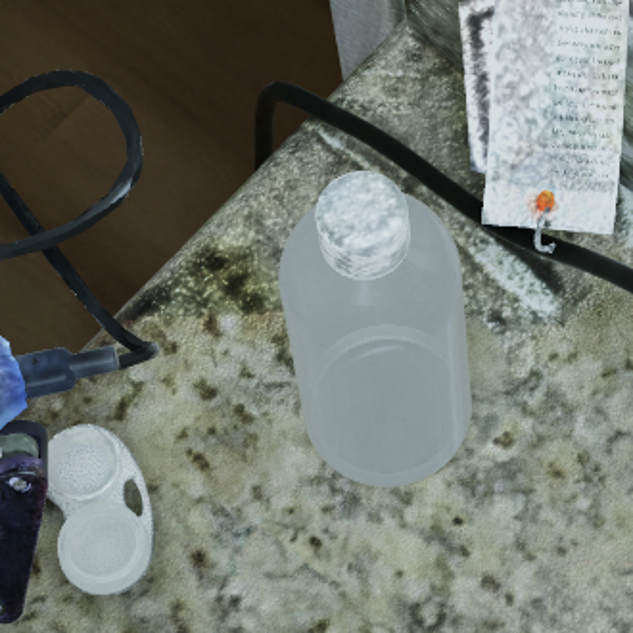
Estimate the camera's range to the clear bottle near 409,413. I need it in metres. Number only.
1.093

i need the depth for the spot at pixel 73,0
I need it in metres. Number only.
2.233

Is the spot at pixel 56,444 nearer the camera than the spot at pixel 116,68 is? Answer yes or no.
yes

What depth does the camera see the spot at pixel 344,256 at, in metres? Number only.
1.018

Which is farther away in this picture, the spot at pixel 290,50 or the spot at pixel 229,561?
spot at pixel 290,50

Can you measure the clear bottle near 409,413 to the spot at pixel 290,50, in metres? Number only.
1.130

